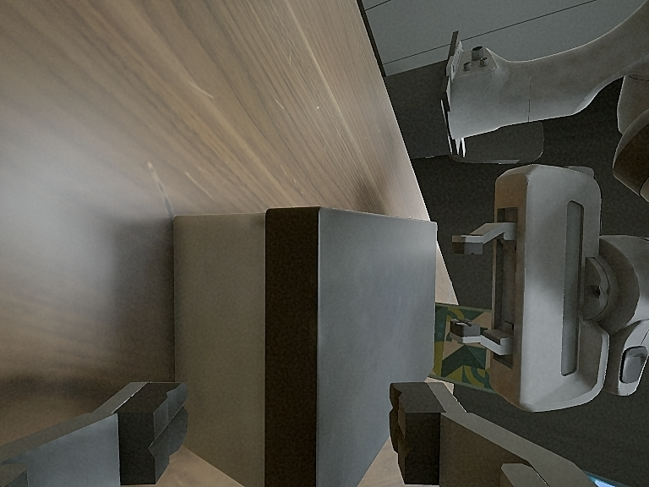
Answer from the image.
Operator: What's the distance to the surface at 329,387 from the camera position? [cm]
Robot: 10.2 cm
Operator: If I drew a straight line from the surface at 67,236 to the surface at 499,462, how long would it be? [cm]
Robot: 14.2 cm
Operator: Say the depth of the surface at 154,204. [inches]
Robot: 5.3 in
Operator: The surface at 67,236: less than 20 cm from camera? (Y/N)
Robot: Y
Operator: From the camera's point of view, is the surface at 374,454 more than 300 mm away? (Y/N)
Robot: N
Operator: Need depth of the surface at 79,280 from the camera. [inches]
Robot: 4.4 in
